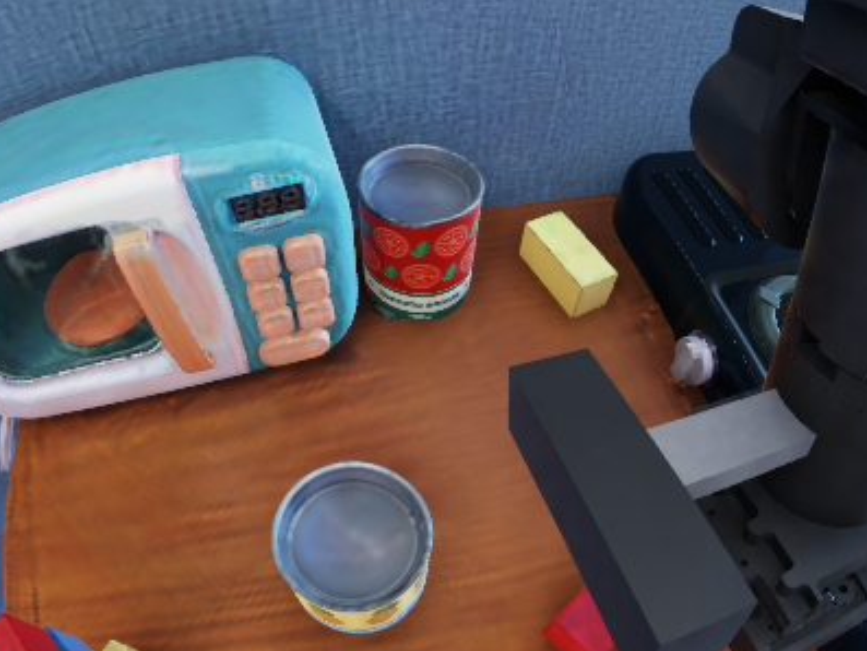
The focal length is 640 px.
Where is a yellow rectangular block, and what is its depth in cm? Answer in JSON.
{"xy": [579, 263], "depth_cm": 36.6}
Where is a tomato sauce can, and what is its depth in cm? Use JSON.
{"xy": [413, 269], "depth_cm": 33.9}
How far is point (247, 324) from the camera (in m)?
0.316
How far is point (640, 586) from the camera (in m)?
0.122
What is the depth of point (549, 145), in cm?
39.8
